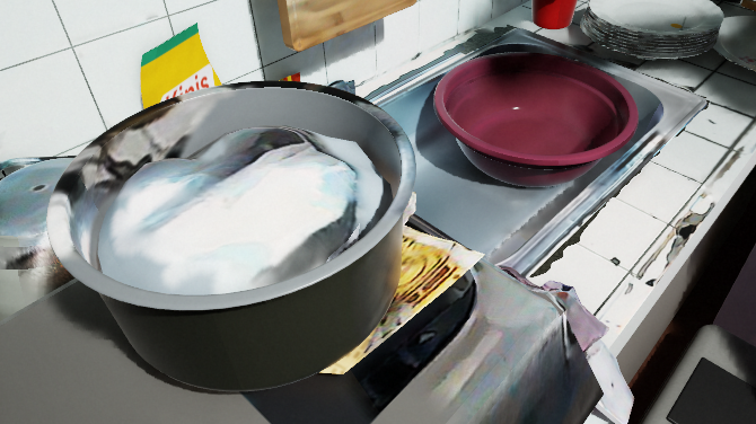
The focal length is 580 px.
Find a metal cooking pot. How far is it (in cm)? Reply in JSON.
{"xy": [298, 179], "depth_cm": 38.4}
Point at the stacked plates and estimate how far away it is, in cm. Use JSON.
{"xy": [631, 5], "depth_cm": 112.7}
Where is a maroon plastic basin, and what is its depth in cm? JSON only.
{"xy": [562, 104], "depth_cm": 107.1}
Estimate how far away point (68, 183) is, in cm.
36.2
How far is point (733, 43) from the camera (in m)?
1.118
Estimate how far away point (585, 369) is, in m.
0.467
